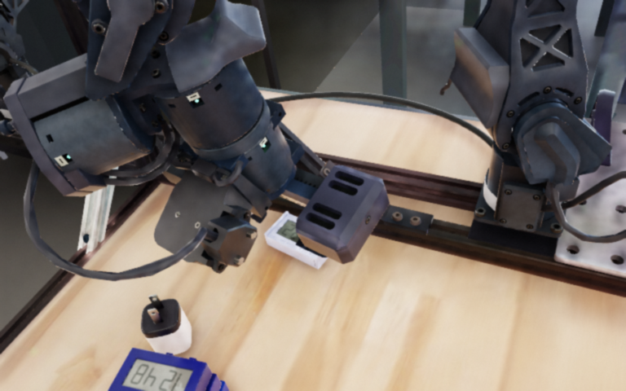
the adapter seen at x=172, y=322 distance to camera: 37.4 cm
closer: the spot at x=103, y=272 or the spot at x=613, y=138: the spot at x=103, y=272
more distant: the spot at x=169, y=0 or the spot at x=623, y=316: the spot at x=623, y=316
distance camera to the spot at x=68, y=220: 186.7 cm
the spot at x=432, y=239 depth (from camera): 42.6 cm
